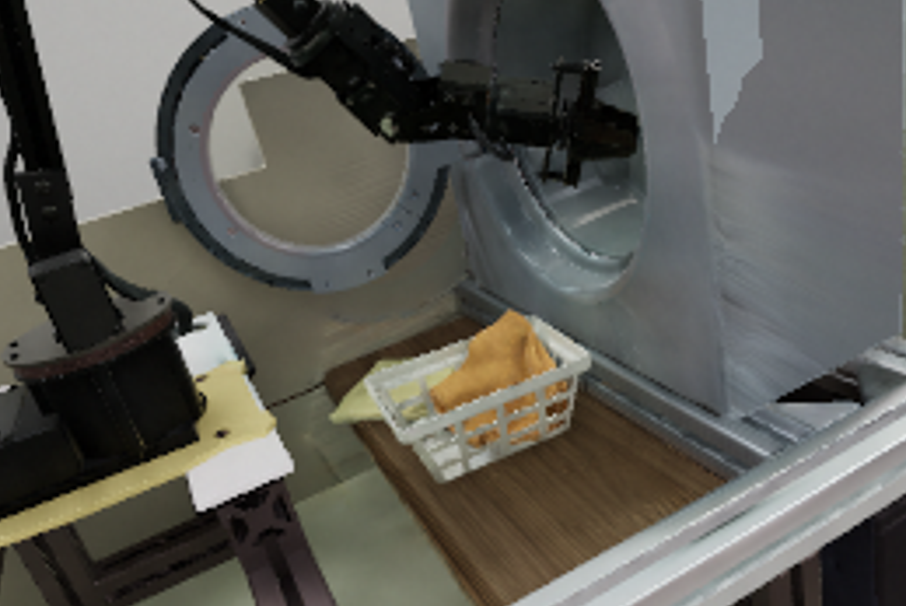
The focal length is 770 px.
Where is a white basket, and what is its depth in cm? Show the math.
Location: (442, 457)
Edges: (395, 433), (590, 361)
Apparent size = sqrt((590 - 395)**2 + (433 - 361)**2) = 208 px
Actual size ~ 14.6 cm
Depth = focal length * actual size / apparent size = 770 * 14.6 / 208 = 54.0 cm
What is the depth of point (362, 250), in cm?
70.2
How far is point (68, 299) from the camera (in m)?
0.414
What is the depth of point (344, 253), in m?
0.700
